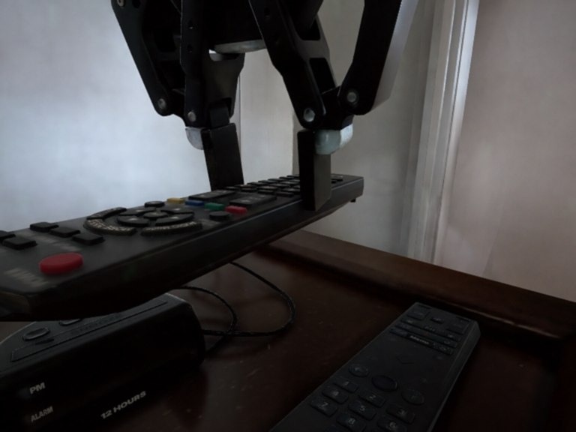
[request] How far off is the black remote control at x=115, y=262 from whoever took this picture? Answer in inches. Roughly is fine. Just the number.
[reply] 3
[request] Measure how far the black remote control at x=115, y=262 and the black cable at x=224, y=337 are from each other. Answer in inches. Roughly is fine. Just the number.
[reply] 7
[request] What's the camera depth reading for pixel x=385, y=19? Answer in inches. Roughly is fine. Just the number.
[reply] 4
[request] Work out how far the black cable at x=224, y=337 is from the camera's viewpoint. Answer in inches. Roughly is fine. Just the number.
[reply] 9
